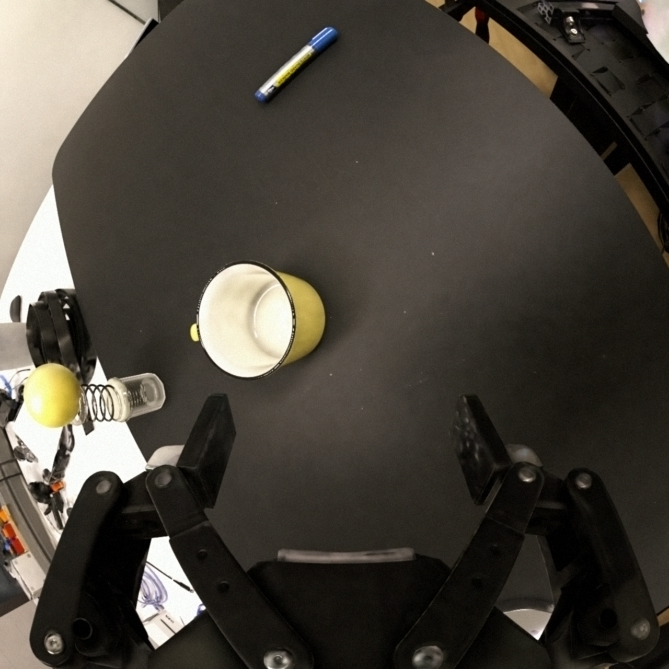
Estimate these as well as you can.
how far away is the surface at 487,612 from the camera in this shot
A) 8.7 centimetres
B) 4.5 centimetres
B) 4.5 centimetres
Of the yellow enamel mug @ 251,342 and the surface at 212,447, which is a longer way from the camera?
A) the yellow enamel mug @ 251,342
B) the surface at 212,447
A) the yellow enamel mug @ 251,342
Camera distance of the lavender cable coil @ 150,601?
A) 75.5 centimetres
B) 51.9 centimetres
B) 51.9 centimetres
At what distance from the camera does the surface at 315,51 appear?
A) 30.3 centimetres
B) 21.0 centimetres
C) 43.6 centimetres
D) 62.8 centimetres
A) 30.3 centimetres
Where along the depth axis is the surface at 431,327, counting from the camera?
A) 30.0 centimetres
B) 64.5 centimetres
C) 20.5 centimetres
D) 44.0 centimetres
A) 30.0 centimetres
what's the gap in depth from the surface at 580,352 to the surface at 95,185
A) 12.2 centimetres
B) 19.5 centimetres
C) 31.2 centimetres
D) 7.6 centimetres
B) 19.5 centimetres
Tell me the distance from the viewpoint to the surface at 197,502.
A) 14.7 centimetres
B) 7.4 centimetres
B) 7.4 centimetres
